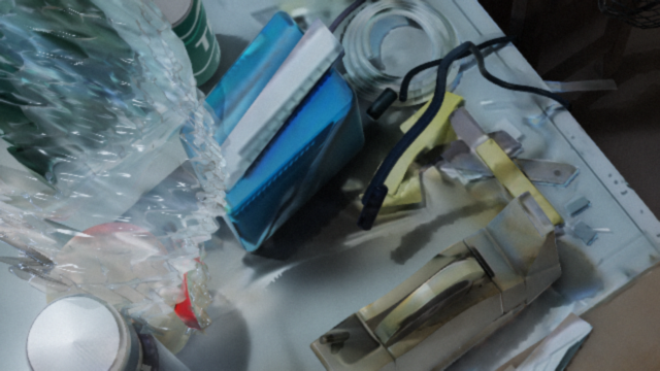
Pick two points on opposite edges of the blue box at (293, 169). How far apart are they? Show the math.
Real size: about 14.9 cm
Endpoints: (236, 237), (356, 97)
Size in the image = sqrt((356 - 236)^2 + (237 - 97)^2) = 184 px
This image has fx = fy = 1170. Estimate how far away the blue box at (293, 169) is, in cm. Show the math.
Distance from the camera = focal length * real size / size in the image = 1170 * 14.9 / 184 = 94.7 cm
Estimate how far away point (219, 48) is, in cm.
103.1
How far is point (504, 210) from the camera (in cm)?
89.0
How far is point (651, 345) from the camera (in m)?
0.923
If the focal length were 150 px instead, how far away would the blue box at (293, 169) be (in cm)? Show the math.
Distance from the camera = focal length * real size / size in the image = 150 * 14.9 / 184 = 12.1 cm
